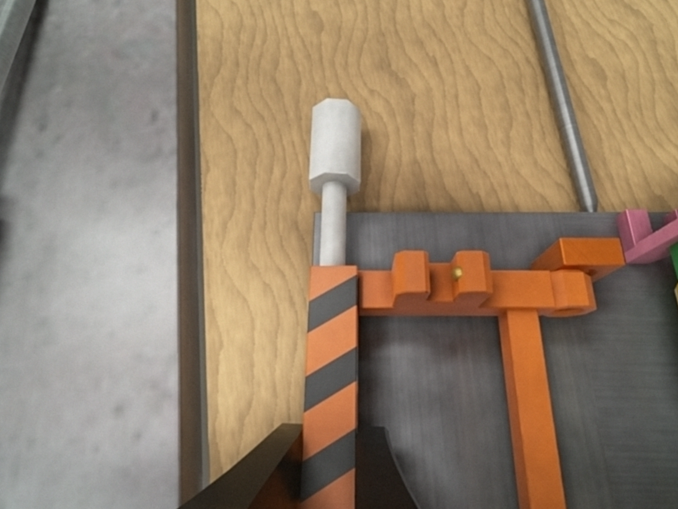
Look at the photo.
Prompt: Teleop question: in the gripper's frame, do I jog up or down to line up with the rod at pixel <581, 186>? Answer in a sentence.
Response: To aim directly at the rod at pixel <581, 186>, the end effector must shift, in its own frame, up.

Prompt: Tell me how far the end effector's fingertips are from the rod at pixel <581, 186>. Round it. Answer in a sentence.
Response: From the end effector fingertips to the rod at pixel <581, 186> it is 0.12 m.

